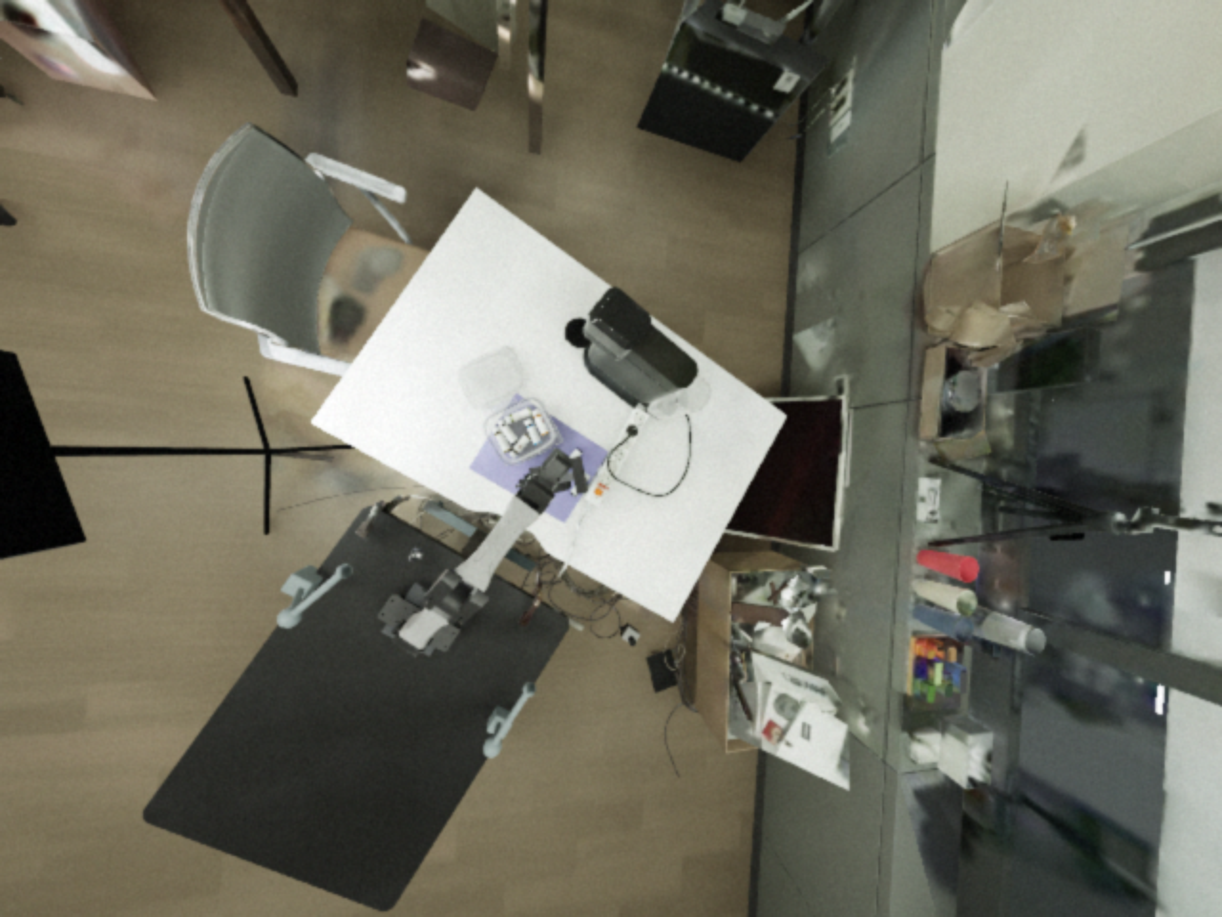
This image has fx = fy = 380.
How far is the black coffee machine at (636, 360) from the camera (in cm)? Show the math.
True size ≈ 28.4 cm
Opposite edges: (589, 313), (670, 394)
Apparent size = √((670 − 589)² + (394 − 313)²) = 115 px
Distance from the camera = focal length × true size / apparent size = 380 × 28.4 / 115 = 93.8 cm
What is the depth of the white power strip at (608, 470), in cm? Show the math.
True size ≈ 35.3 cm
Opposite edges: (586, 511), (642, 411)
Apparent size = √((642 − 586)² + (511 − 411)²) = 115 px
Distance from the camera = focal length × true size / apparent size = 380 × 35.3 / 115 = 116.6 cm
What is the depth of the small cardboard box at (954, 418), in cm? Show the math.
True size ≈ 39.9 cm
Opposite edges: (951, 346), (956, 462)
Apparent size = √((956 − 951)² + (462 − 346)²) = 116 px
Distance from the camera = focal length × true size / apparent size = 380 × 39.9 / 116 = 130.7 cm
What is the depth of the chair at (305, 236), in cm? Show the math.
True size ≈ 55.9 cm
Opposite edges: (259, 344), (337, 162)
Apparent size = √((337 − 259)² + (344 − 162)²) = 198 px
Distance from the camera = focal length × true size / apparent size = 380 × 55.9 / 198 = 107.3 cm
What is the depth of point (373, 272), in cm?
127.3
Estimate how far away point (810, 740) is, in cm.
145.6
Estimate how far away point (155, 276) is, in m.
1.521
